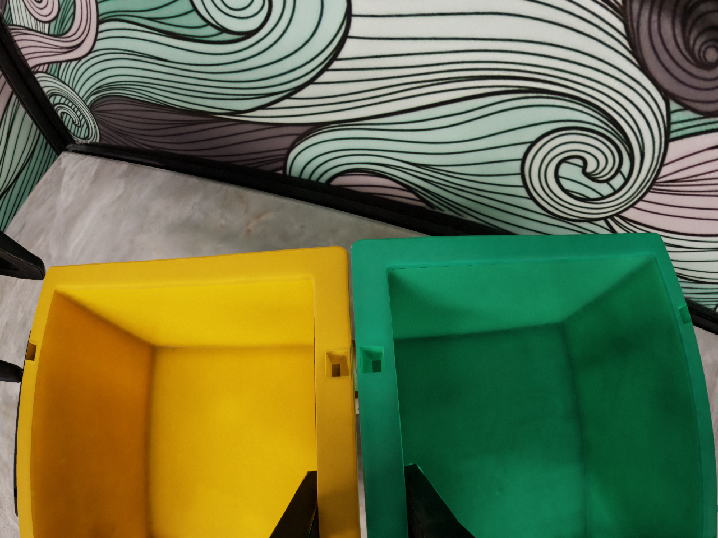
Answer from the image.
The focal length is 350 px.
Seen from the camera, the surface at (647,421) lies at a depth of 9.3 centimeters.
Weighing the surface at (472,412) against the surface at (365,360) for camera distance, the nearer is the surface at (365,360).
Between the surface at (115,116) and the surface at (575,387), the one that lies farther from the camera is the surface at (115,116).
